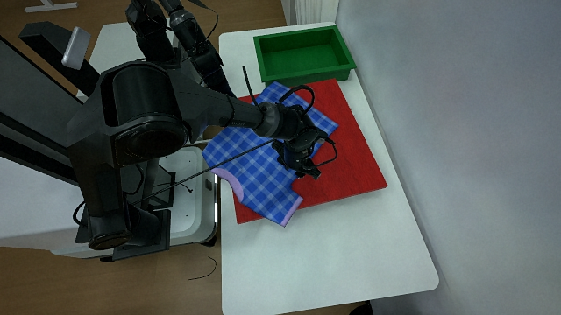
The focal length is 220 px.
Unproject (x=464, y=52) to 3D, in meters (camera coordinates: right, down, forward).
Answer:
(0.387, -0.221, 0.462)

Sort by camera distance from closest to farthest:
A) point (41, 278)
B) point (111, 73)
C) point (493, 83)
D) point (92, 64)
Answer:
point (111, 73) → point (493, 83) → point (92, 64) → point (41, 278)

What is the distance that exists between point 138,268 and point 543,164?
5.644 feet

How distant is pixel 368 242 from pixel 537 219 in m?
0.360

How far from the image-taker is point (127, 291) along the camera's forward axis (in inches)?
49.43

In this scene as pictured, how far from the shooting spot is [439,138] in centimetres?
56.0

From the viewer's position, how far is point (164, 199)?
1.033m

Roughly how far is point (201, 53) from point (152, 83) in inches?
12.19

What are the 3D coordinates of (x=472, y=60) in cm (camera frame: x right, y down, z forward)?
(39.1, -19.7, 44.6)

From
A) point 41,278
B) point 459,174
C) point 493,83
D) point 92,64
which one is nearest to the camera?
point 493,83

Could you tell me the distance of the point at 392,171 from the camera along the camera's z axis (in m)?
0.749

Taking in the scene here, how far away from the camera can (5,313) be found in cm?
122.3

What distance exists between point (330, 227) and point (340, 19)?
1015 mm

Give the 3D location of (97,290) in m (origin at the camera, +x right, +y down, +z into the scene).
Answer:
(-1.053, 0.765, 1.263)

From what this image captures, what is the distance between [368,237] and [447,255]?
0.197 metres

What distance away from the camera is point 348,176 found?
0.663 m

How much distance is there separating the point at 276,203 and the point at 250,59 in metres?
0.715

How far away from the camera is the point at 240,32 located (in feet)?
3.640

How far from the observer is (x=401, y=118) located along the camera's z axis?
2.316 ft

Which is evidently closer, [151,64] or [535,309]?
[151,64]

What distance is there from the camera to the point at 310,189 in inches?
25.51

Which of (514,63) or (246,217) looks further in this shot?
(246,217)

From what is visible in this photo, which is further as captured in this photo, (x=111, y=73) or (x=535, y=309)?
(x=535, y=309)
